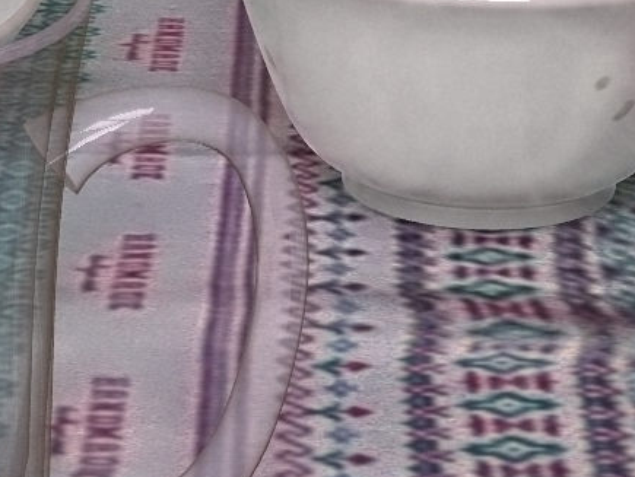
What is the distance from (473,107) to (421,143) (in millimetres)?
14

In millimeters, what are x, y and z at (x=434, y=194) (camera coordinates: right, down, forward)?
(22, -8, 627)

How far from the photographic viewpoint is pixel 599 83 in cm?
60.9

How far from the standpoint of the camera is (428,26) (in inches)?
23.56

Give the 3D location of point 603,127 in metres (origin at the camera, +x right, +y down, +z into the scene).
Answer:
(0.052, -0.020, 0.618)

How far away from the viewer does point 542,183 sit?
623 millimetres

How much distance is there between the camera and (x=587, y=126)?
24.23 inches

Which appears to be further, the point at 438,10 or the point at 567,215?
the point at 567,215

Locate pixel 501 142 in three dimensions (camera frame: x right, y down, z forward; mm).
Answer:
(34, -18, 614)

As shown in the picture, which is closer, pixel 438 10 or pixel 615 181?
pixel 438 10

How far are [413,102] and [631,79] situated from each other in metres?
0.04

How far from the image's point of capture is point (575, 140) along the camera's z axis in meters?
0.62

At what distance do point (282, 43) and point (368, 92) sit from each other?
21 millimetres

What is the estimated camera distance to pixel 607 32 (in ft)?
1.98

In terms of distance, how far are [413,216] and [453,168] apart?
22 millimetres

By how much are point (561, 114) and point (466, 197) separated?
0.03m

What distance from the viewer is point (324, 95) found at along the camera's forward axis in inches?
24.50

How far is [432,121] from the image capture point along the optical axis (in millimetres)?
612

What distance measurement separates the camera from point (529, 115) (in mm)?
610
